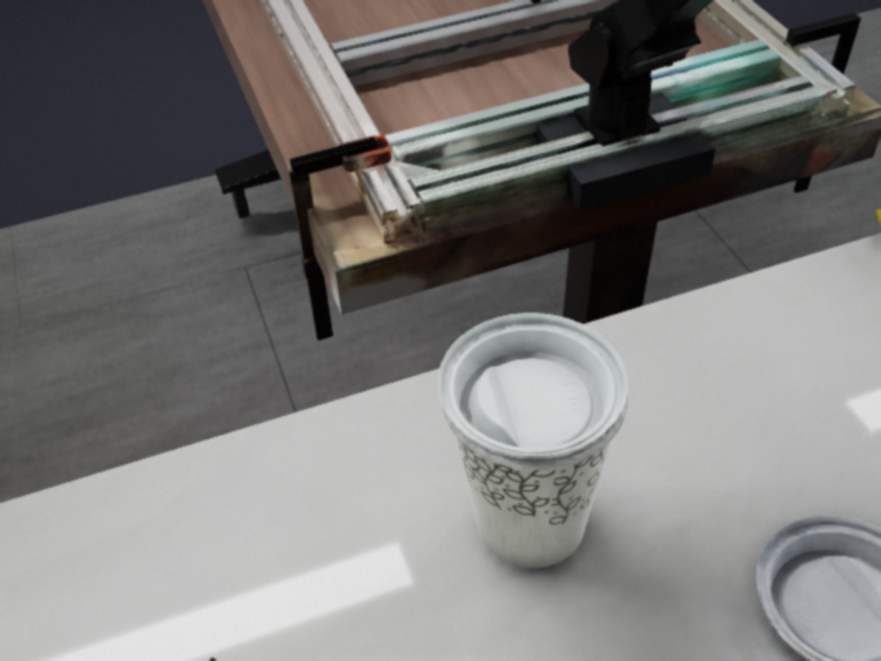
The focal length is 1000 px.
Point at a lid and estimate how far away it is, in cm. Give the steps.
Pixel: (552, 375)
Endpoints: (437, 386), (627, 386)
Apparent span = 627 - 437 = 190 px
Physical span ≈ 9.2 cm
Distance = focal length · physical span / apparent span = 1000 · 9.2 / 190 = 48.4 cm
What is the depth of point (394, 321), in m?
1.889
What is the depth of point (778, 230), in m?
2.017
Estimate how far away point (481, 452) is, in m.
0.462
